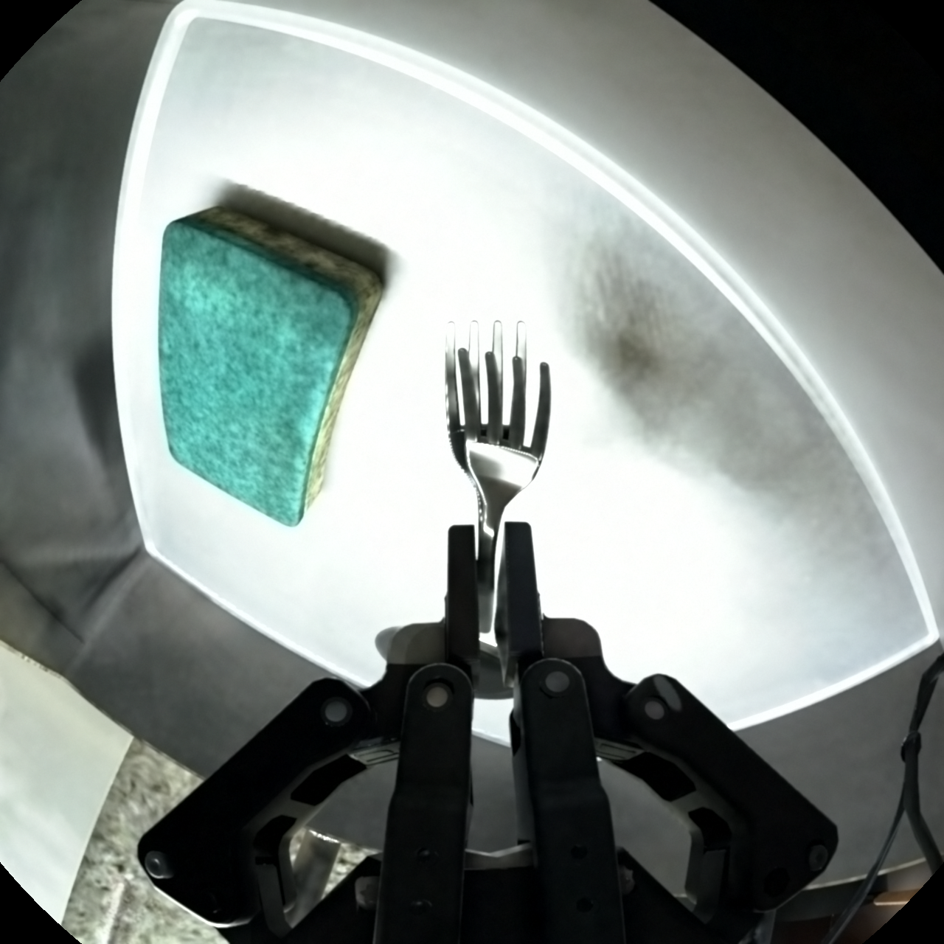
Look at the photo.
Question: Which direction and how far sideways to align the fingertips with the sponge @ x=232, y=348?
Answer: 75 millimetres left, approximately.

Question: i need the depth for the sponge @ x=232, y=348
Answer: Around 108 millimetres.

